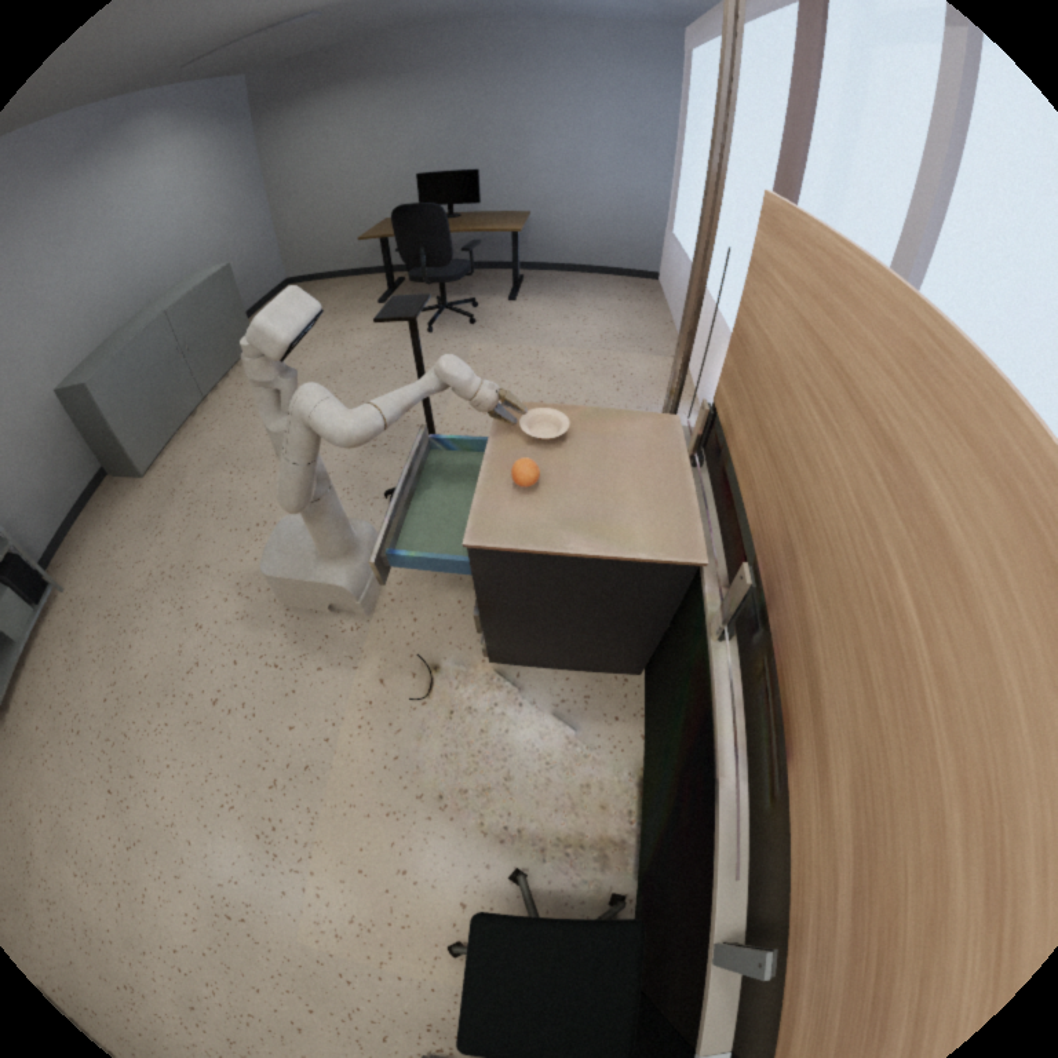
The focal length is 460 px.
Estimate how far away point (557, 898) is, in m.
1.237
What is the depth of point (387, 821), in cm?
140.2
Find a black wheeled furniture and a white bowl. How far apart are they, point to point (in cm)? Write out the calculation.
Black wheeled furniture: at (411, 307), depth ≈ 168.6 cm
White bowl: at (546, 424), depth ≈ 145.9 cm
Offset across the image ≈ 77.0 cm
Depth offset = 168.6 - 145.9 = 22.7 cm
Distance = √(offset across the image² + depth offset²) = √(77.0² + 22.7²) = 80.3 cm
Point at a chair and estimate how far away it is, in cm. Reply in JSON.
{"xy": [564, 993], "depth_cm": 70.9}
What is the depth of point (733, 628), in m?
1.017
